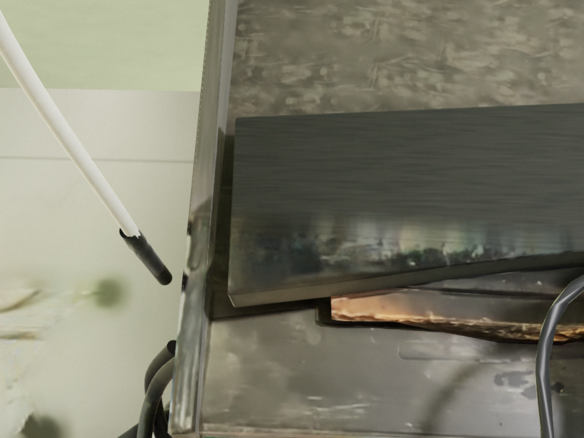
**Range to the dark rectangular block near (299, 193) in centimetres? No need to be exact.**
64 cm

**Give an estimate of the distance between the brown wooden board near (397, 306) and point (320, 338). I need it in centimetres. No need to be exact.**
5 cm

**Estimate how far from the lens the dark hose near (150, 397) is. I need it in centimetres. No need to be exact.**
75 cm

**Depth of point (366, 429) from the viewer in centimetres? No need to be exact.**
64 cm

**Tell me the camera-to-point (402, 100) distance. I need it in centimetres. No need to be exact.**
71 cm

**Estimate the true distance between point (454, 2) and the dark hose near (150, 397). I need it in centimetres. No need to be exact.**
34 cm

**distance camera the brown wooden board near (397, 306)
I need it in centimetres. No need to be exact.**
64 cm

